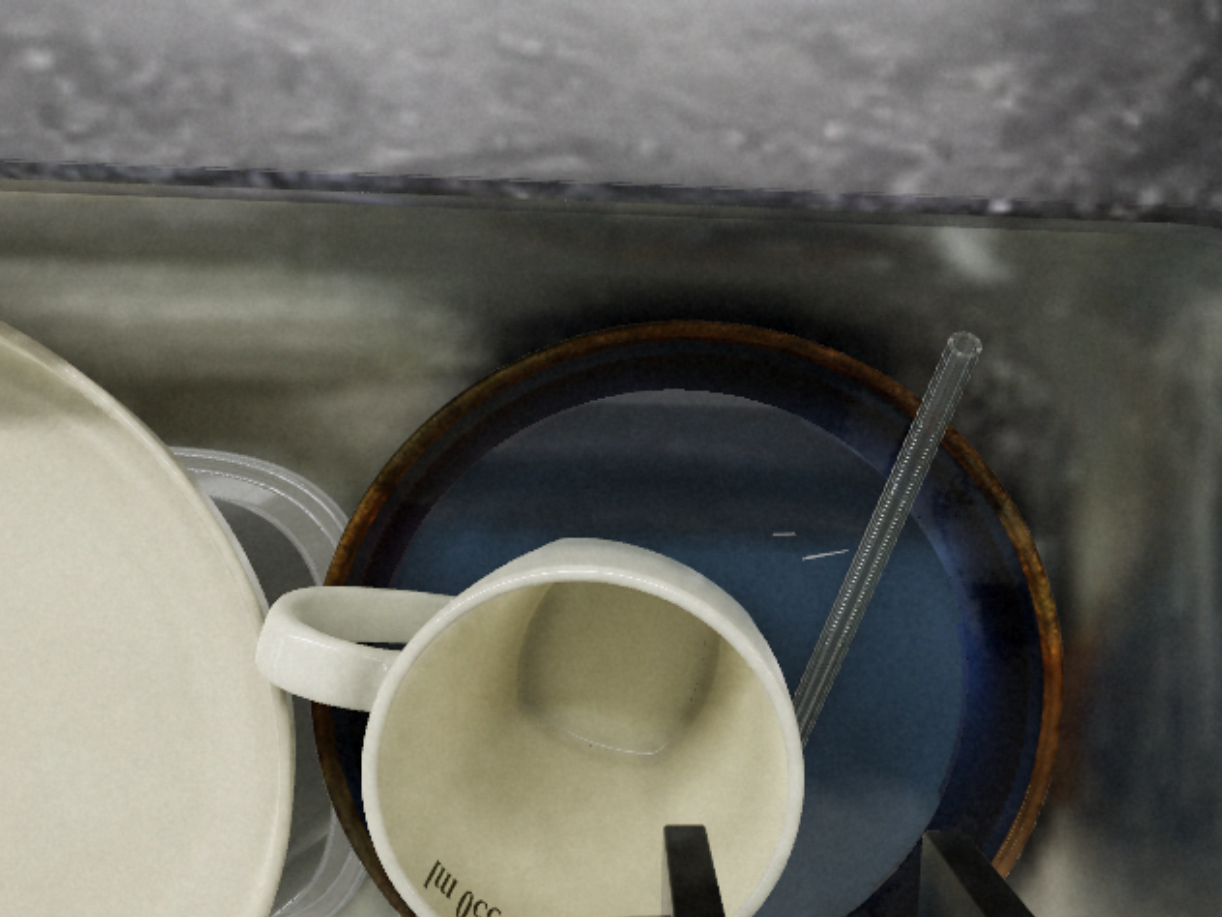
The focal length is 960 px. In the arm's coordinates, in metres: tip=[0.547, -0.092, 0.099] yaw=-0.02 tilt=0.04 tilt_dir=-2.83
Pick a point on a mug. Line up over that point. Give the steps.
Mug: at (575, 825)
Going straight down, the gripper lands at: (773, 760)
Gap right in the image ≈ -0.049 m
Gap up in the image ≈ -0.034 m
Image right, in the arm's axes = (cos(yaw), sin(yaw)) = (cos(-0.02), sin(-0.02)) = (1.000, -0.020)
Image up, in the arm's axes = (-sin(yaw), cos(yaw)) = (0.020, 1.000)
Move = gap right * image right + gap up * image up = -0.049 * (1.000, -0.020) + (-0.034) * (0.020, 1.000) = (-0.050, -0.033) m
Target = tip + move = (0.547, -0.092) + (-0.050, -0.033) = (0.497, -0.125) m
Length of the move = sqrt((-0.050)^2 + (-0.033)^2) = 0.060 m
Lined up to begin with (within 0.02 m)? 0.060 >= 0.02, so no
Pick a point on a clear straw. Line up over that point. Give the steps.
Clear straw: at (931, 414)
Going straight down, the gripper lands at: (773, 760)
Gap right in the image ≈ 0.046 m
Gap up in the image ≈ 0.082 m
Image right, in the arm's axes = (cos(yaw), sin(yaw)) = (cos(-0.02), sin(-0.02)) = (1.000, -0.020)
Image up, in the arm's axes = (-sin(yaw), cos(yaw)) = (0.020, 1.000)
Move = gap right * image right + gap up * image up = 0.046 * (1.000, -0.020) + 0.082 * (0.020, 1.000) = (0.048, 0.081) m
Target = tip + move = (0.547, -0.092) + (0.048, 0.081) = (0.595, -0.011) m
Length of the move = sqrt(0.048^2 + 0.081^2) = 0.094 m
Lined up to begin with (within 0.02 m)? 0.094 >= 0.02, so no
